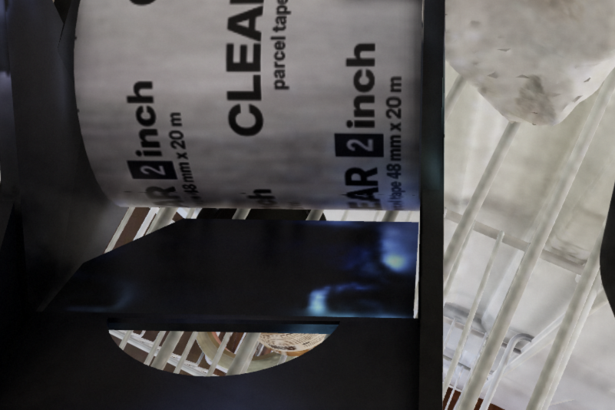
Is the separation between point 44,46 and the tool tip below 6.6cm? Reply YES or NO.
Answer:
YES
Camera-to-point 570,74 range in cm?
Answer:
10.9
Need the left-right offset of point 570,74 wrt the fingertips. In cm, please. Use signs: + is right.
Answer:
3.6
